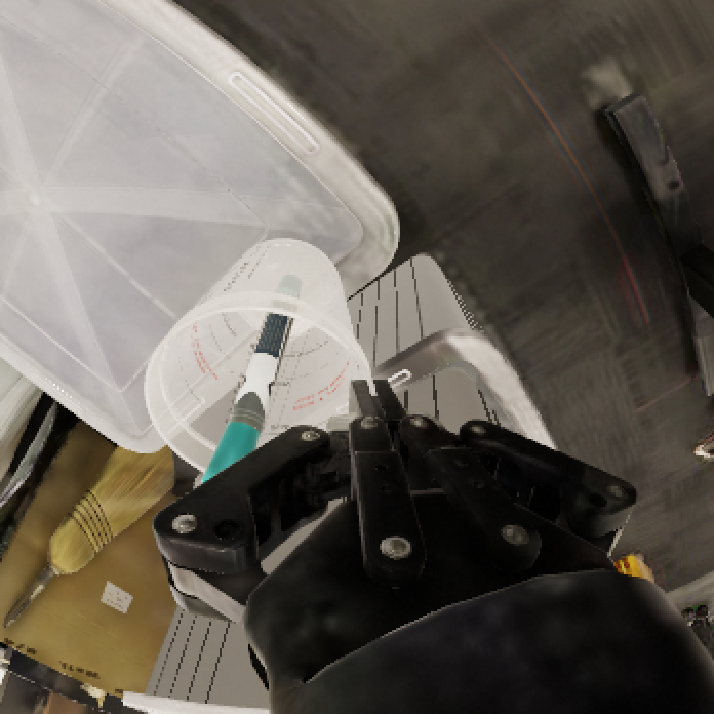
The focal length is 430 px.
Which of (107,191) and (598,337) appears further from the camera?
(598,337)

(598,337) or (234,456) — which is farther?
(598,337)

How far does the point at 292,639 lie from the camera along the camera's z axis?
5.8cm

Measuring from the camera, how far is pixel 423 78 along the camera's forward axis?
0.508 meters

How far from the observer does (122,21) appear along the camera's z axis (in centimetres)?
22.5

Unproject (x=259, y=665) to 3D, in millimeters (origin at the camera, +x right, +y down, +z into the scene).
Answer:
(-18, 60, 66)

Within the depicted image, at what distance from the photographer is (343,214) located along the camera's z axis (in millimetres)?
329

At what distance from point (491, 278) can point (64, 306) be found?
61.4cm

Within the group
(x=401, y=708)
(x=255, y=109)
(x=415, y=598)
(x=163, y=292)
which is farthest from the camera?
(x=163, y=292)

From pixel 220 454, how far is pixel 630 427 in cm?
98.5

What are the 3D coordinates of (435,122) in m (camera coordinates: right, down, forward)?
(0.117, -0.338, 0.543)

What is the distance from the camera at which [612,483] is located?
0.334 feet

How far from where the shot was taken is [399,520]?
0.081 metres

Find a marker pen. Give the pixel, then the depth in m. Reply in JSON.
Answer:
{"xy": [278, 333], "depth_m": 0.211}

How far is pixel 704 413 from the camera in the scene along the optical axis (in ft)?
2.655

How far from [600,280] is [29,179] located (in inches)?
32.04

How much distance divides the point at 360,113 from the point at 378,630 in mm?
621

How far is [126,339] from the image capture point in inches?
15.89
